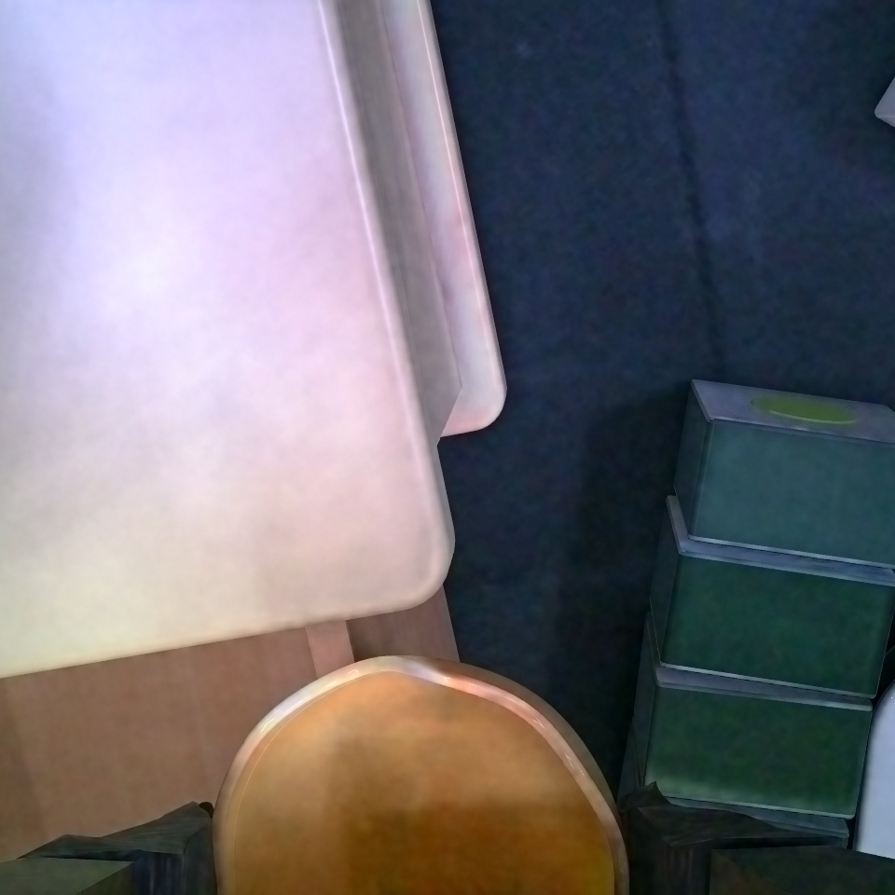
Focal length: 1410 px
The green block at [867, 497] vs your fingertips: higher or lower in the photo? higher
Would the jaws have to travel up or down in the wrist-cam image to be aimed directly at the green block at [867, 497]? up
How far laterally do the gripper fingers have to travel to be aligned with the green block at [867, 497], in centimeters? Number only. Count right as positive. 7.2
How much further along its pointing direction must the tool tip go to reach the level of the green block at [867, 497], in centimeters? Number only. 7.9
